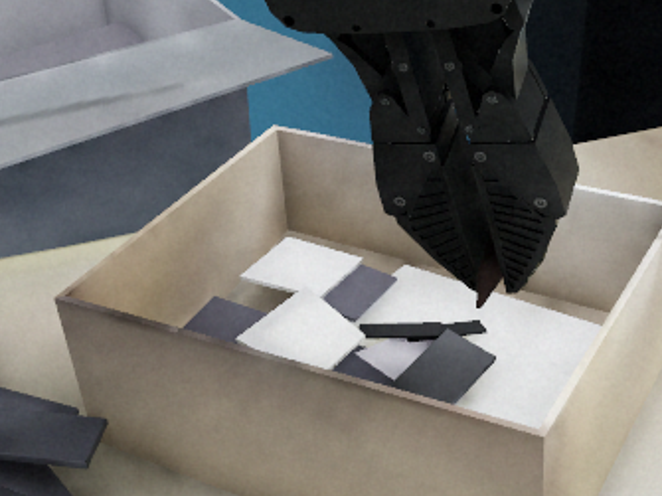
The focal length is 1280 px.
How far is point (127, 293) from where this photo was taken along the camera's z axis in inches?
20.93

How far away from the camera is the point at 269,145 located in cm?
61.8

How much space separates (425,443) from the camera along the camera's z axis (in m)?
0.44

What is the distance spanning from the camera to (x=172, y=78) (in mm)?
1134

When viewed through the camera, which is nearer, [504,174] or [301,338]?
[504,174]

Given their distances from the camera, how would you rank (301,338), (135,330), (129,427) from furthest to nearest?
(301,338), (129,427), (135,330)

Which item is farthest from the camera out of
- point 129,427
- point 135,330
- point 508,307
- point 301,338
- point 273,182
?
point 273,182

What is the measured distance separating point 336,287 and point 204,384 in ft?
0.43

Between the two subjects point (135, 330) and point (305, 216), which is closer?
point (135, 330)

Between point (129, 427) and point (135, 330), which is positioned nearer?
point (135, 330)

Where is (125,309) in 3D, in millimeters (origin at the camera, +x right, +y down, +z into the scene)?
(-85, 26, 533)

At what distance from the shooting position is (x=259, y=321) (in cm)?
56.7

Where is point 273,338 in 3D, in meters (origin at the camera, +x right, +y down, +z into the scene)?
(-0.025, 0.040, 0.557)

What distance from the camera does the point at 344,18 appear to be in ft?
1.31

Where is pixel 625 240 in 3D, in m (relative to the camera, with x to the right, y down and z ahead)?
(0.131, -0.004, 0.567)

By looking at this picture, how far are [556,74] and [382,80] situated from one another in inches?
25.85

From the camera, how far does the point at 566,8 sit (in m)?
1.02

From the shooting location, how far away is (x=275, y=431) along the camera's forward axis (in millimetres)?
477

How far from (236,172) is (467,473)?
21.0 cm

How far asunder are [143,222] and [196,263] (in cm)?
77.0

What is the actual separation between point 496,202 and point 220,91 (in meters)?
0.67

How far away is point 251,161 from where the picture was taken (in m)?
0.60

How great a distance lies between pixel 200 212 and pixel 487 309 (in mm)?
139
